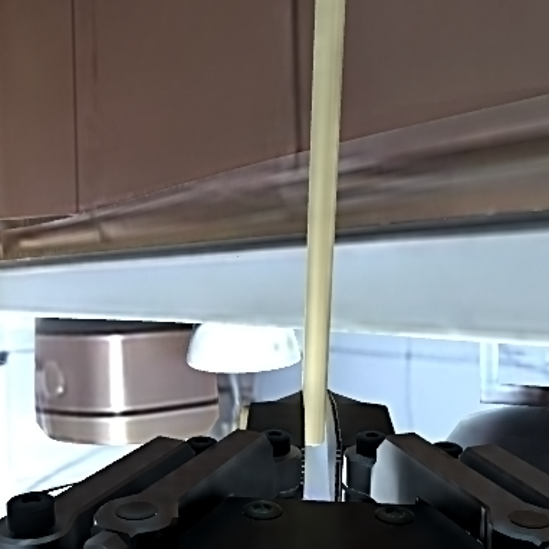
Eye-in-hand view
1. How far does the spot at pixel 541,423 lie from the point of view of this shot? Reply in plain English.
The picture puts the spot at pixel 541,423 at a depth of 65.2 cm.
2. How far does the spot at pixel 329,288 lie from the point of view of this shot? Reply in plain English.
The picture puts the spot at pixel 329,288 at a depth of 21.6 cm.
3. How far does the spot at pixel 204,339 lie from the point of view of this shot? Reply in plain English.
The picture puts the spot at pixel 204,339 at a depth of 117.8 cm.
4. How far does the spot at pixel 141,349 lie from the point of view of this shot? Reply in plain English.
The picture puts the spot at pixel 141,349 at a depth of 140.0 cm.
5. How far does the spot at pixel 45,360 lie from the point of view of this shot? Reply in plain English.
The picture puts the spot at pixel 45,360 at a depth of 143.9 cm.
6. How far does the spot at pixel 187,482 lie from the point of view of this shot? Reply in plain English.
The picture puts the spot at pixel 187,482 at a depth of 13.1 cm.
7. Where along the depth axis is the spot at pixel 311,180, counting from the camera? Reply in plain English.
Seen from the camera, the spot at pixel 311,180 lies at a depth of 20.8 cm.
